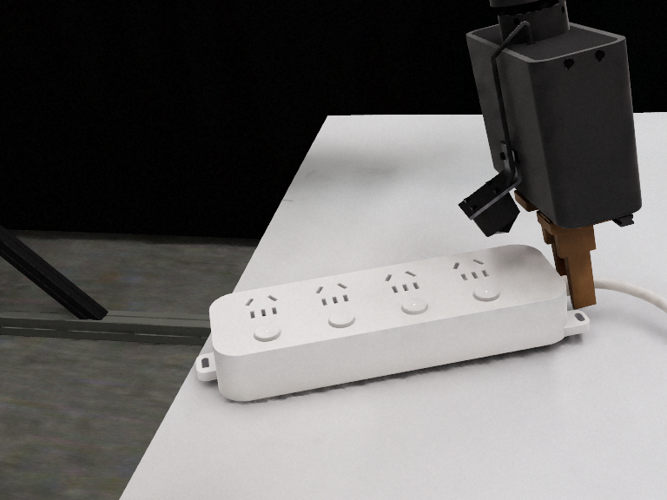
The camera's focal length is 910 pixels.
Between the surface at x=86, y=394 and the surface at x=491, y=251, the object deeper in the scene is the surface at x=86, y=394.
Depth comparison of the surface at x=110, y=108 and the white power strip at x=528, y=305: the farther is the surface at x=110, y=108.
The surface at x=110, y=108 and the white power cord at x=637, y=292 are 5.9 ft apart.
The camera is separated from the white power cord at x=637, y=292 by 1.8 ft.
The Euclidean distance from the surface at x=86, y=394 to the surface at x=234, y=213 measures 2.1 ft.
